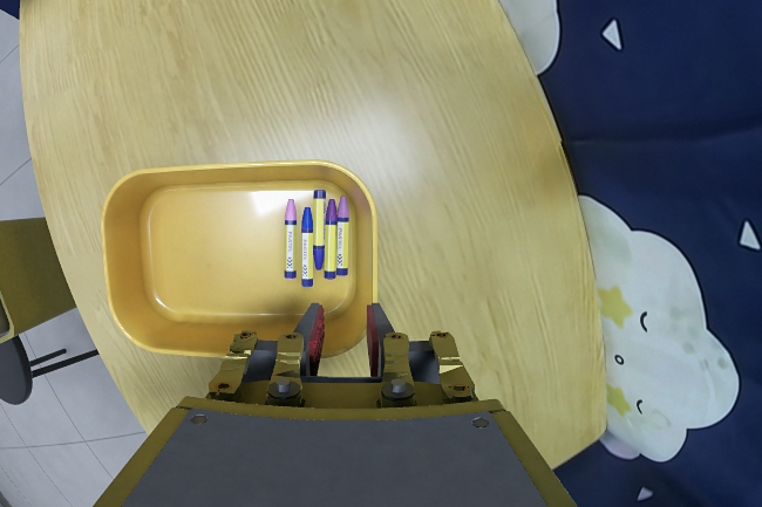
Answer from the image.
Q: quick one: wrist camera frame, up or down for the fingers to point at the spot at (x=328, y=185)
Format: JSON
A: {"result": "up"}
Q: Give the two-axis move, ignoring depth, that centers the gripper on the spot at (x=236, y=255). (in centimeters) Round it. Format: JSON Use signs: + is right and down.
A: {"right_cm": -11, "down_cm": -2}
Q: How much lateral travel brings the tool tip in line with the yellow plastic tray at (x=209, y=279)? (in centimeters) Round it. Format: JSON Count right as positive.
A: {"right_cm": -14}
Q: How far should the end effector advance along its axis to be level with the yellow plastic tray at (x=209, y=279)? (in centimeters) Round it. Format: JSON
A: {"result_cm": 12}
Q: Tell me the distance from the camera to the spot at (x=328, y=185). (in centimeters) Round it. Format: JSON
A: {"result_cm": 33}
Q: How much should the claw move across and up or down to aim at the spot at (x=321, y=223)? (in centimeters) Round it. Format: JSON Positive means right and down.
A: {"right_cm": -2, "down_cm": -5}
